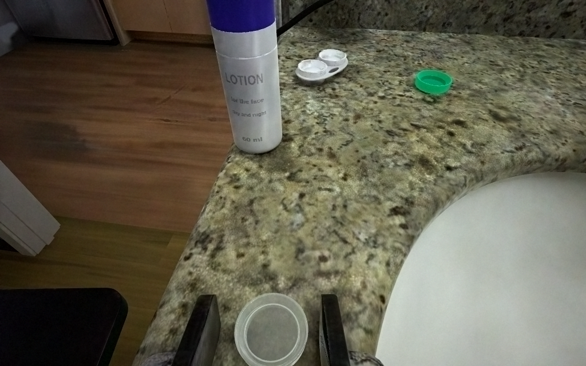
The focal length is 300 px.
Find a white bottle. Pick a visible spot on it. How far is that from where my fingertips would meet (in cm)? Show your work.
Where the fingertips would meet: pixel (269, 306), depth ≈ 13.5 cm
White bottle: pixel (253, 90), depth ≈ 18.1 cm
Forward = object depth - fingertip depth = 18.1 - 13.5 = 4.6 cm
Right of the fingertips ≈ -1.3 cm
Down from the fingertips ≈ -11.1 cm
Straight-line distance = sqrt(forward^2 + right^2 + down^2) = sqrt(4.6^2 + (-1.3)^2 + (-11.1)^2) = 12.1 cm
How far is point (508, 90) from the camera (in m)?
0.282
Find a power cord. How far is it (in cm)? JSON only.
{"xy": [287, 26], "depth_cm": 34.5}
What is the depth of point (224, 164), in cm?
21.6
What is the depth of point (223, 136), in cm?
163.1
